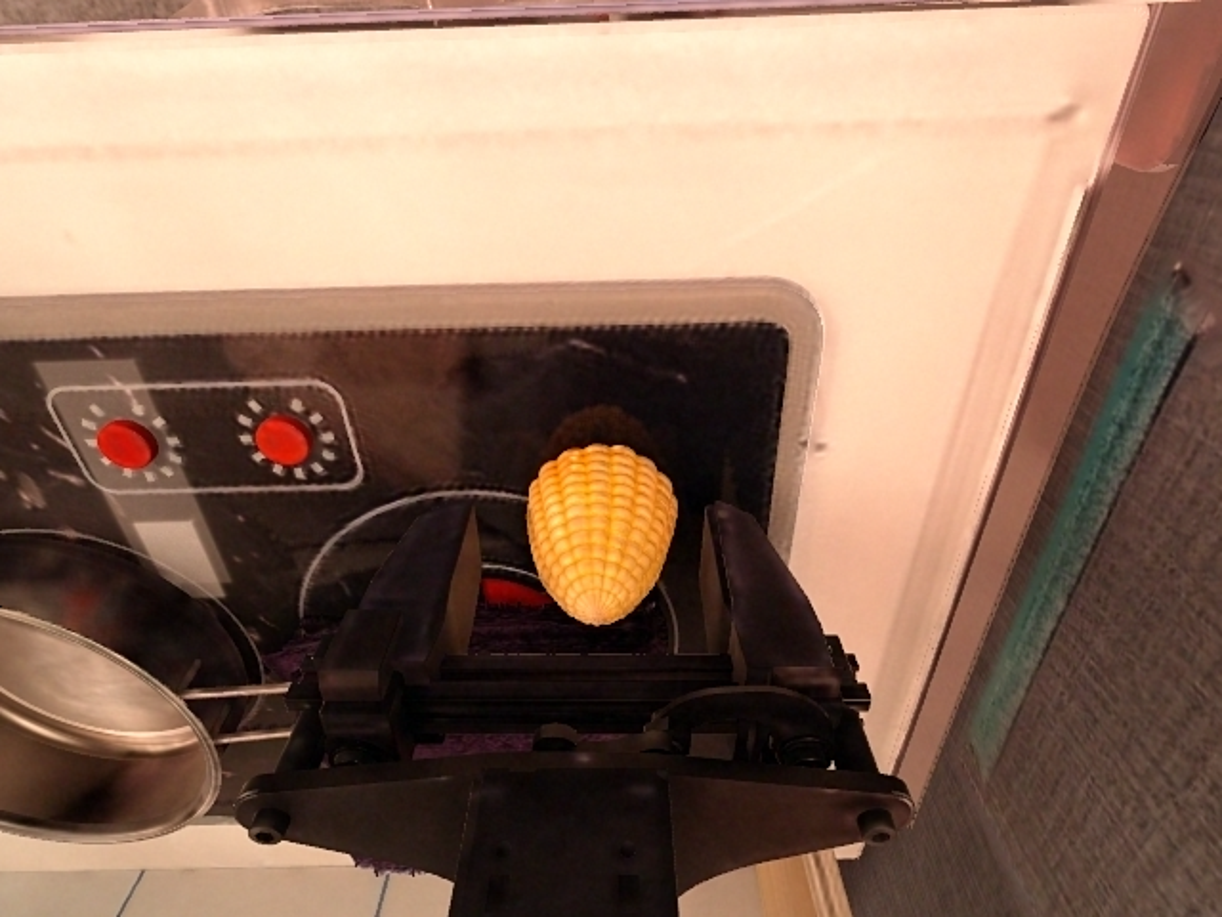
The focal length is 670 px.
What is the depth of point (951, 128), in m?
0.126
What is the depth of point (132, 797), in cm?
20.3
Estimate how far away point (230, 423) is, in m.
0.155
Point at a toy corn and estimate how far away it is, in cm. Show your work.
Location: (594, 491)
Edges: (529, 534), (671, 534)
Size in pixels = 671 - 529 = 142 px
True size ≈ 3.2 cm
Depth = focal length · true size / size in pixels = 670 · 3.2 / 142 = 15.1 cm
